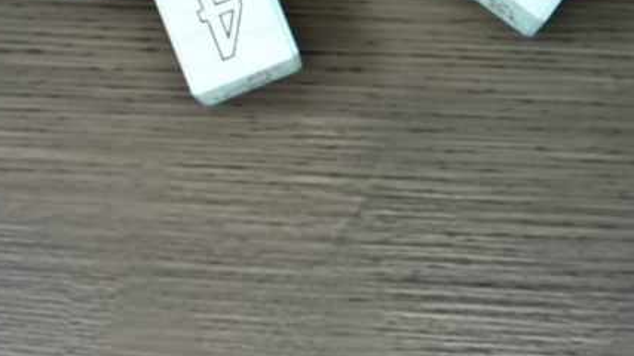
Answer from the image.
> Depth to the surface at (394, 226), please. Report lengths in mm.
Depth: 376mm.
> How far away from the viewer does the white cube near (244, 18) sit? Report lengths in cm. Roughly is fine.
It's 35cm away.
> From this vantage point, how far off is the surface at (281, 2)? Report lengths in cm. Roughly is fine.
Looks like 38cm.
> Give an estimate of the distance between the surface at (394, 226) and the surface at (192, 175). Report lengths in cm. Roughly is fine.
Looks like 6cm.
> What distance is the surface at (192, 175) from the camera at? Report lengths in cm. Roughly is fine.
Roughly 38cm from the viewpoint.
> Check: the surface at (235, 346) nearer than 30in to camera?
yes
